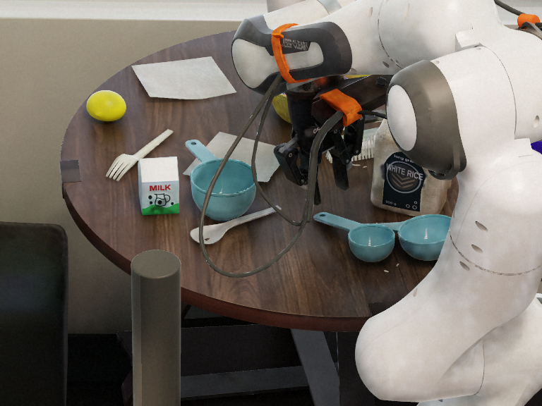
[request] Can you tell me which is farther away, the white spoon @ column 221, row 228 or the spot at pixel column 47, row 206?
[reply] spot at pixel column 47, row 206
[request] Can you tell me which is farther away, the spot at pixel column 171, row 80 or the spot at pixel column 375, row 99?
[reply] spot at pixel column 171, row 80
[request] Can you tell me which is farther away, the spot at pixel column 214, row 235 or the spot at pixel column 377, row 367?
[reply] spot at pixel column 214, row 235
[request] dist the white spoon @ column 221, row 228 to the white box @ column 165, row 183 (metres)?
[reply] 0.10
[request] What's the distance from my viewpoint to the white box @ column 165, row 183 (metres)?
[reply] 2.46
[request] Estimate the true distance between the smaller blue ladle @ column 365, row 243 and the spot at pixel column 183, row 264. Measure in metres.
[reply] 0.25
[request] Estimate the real-world distance between the spot at pixel column 377, row 367 and the spot at pixel column 375, row 99. Measure in metres.
[reply] 0.42
